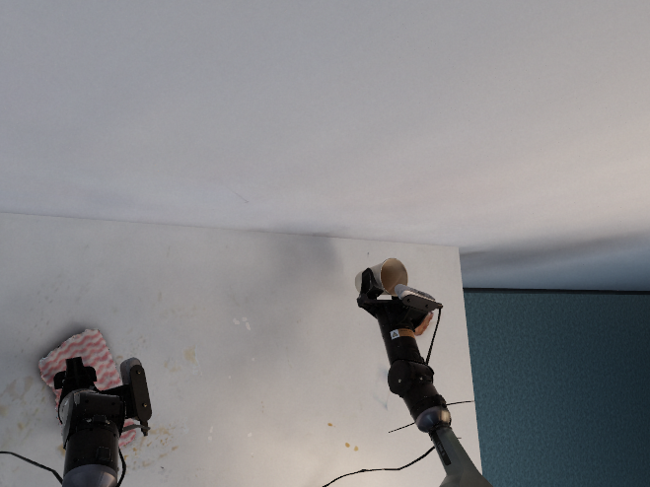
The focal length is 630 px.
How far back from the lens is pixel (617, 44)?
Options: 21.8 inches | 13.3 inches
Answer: 21.8 inches
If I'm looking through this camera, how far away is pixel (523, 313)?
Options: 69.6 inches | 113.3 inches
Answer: 113.3 inches
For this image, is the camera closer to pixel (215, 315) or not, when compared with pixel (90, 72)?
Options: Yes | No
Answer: No
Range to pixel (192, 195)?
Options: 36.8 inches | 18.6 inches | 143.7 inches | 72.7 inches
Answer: 36.8 inches
